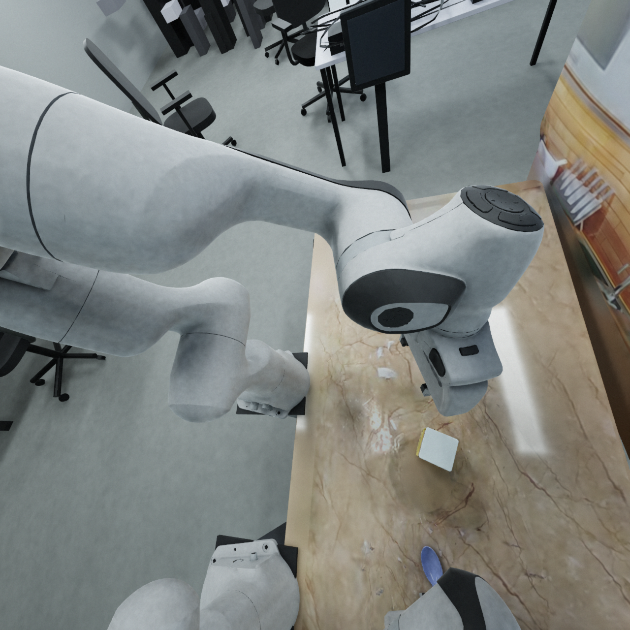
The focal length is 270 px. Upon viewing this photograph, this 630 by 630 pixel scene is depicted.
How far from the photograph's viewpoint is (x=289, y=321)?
173.5cm

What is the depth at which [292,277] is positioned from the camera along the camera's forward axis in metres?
1.882

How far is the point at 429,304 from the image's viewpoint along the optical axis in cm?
23.7

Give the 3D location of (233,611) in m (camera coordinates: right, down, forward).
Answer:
(-0.130, 0.469, 0.429)

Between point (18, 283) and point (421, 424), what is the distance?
71.0 cm

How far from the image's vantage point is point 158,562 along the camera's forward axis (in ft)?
4.459

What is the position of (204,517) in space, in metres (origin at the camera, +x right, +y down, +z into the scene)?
(-0.568, 1.036, 1.385)

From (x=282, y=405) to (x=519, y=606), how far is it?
21.95 inches

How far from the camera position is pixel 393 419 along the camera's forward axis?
64.9 centimetres

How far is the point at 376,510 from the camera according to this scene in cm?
58.4

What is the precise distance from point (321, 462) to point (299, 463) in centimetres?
5.7

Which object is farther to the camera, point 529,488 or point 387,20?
point 387,20

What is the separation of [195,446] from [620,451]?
5.645 feet

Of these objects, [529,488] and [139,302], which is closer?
[139,302]

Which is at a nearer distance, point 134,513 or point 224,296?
point 224,296

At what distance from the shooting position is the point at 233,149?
9.36 inches

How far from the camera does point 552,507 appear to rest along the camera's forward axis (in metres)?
0.507
